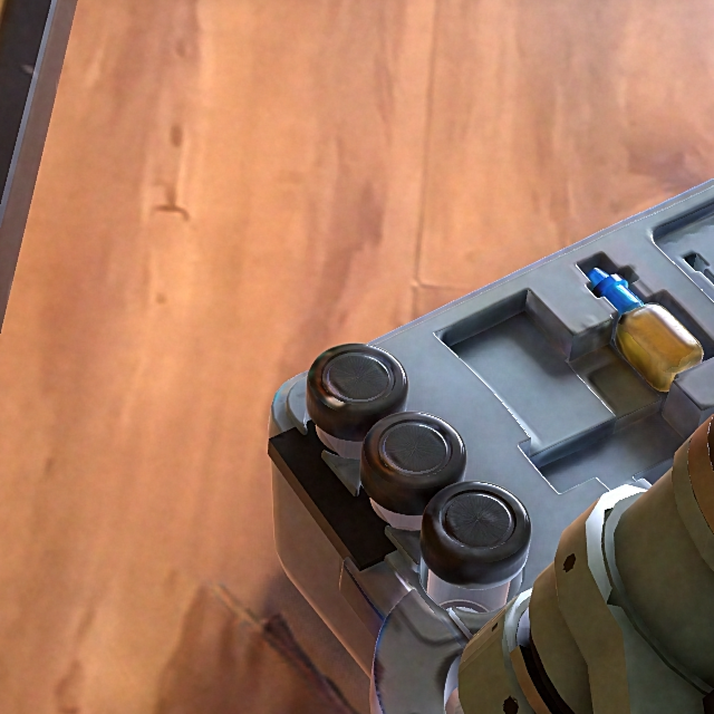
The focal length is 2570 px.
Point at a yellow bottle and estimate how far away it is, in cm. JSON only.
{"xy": [644, 334], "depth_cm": 93.0}
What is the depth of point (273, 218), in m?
1.092
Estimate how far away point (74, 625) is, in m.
0.943
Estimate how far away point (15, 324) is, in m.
1.042
